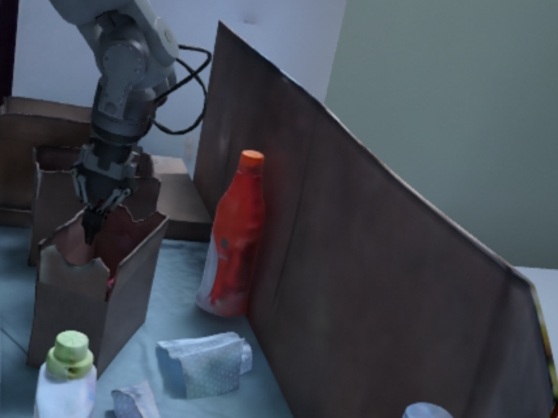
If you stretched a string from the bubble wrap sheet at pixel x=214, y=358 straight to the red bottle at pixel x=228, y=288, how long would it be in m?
0.2 m
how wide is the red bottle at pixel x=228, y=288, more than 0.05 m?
yes
